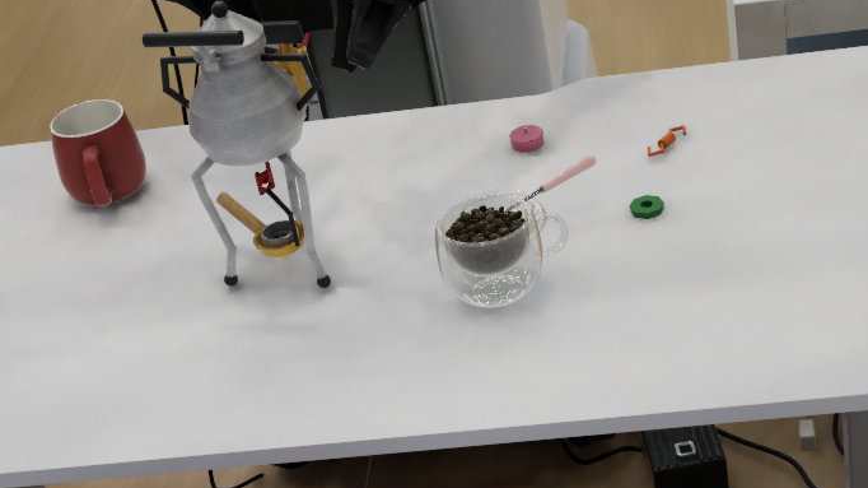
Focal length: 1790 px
which farther the clear coffee cup at [518, 264] vs the red cup at [87, 140] = red cup
the red cup at [87, 140] width across (metres) = 0.09
